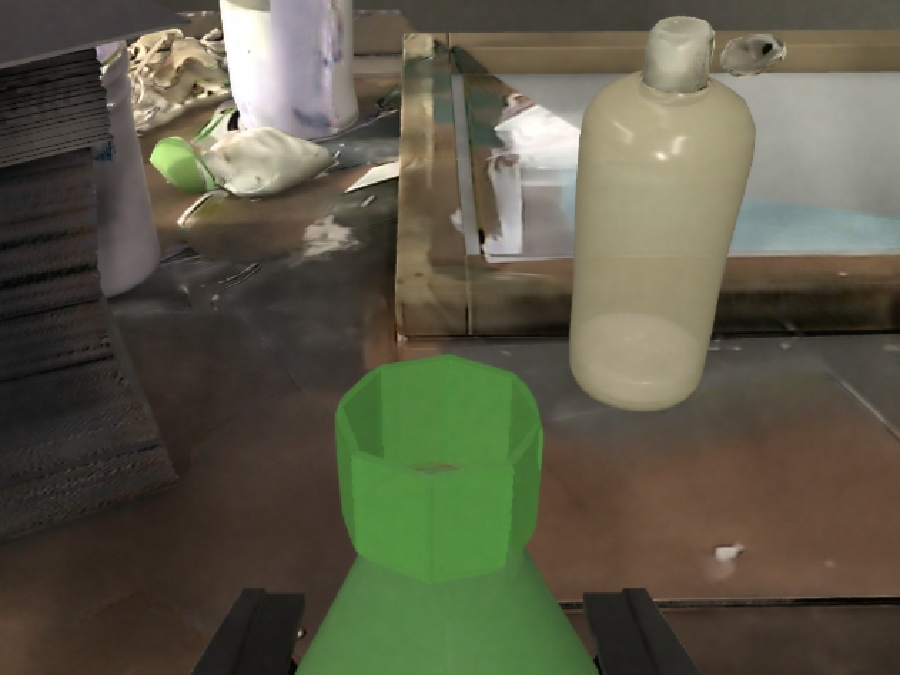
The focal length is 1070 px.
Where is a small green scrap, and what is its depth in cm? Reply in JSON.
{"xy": [184, 170], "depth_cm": 81.2}
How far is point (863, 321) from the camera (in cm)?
66.8
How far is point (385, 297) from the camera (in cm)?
70.8
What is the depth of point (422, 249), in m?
0.69
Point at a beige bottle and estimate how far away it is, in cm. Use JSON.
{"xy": [628, 181], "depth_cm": 50.7}
